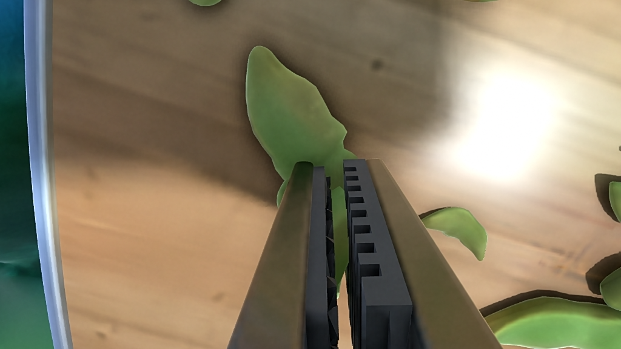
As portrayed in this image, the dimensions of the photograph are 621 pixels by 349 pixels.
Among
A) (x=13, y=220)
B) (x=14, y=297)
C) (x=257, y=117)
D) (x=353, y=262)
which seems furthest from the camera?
(x=14, y=297)

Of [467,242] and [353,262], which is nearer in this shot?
[353,262]

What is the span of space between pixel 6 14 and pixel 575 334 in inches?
8.42

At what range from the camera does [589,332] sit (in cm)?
9.6

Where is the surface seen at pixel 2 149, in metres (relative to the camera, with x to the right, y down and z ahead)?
(-0.132, -0.011, 0.157)

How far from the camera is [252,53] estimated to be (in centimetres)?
6.9

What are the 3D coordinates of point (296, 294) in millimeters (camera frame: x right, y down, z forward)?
(-1, 11, 34)

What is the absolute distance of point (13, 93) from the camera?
0.498 ft

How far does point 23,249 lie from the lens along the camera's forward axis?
23.8cm

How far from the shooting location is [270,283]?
0.036 meters

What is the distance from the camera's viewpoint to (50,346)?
0.309 meters

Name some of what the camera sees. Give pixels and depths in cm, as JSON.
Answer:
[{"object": "pod shell", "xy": [285, 108], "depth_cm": 6.6}]

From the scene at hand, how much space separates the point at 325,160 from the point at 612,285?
0.083 metres

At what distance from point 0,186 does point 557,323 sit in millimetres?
223

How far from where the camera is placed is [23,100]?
0.157 m

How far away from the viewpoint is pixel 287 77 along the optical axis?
0.067m

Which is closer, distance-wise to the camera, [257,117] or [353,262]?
[353,262]
